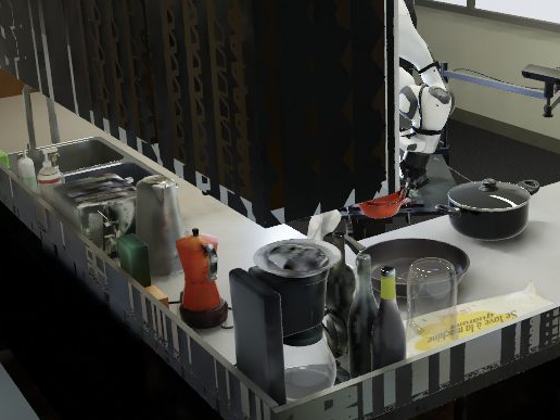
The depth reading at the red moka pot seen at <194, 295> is 8.2 ft.
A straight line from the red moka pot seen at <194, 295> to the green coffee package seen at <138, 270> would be 0.6 ft long.
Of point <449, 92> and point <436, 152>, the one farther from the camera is point <436, 152>.
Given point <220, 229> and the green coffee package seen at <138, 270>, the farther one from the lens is point <220, 229>.
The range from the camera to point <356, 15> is 5.9 ft.
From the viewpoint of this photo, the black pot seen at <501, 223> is 9.6 ft away.
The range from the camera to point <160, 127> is 7.1 ft.
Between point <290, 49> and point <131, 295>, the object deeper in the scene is point <131, 295>.
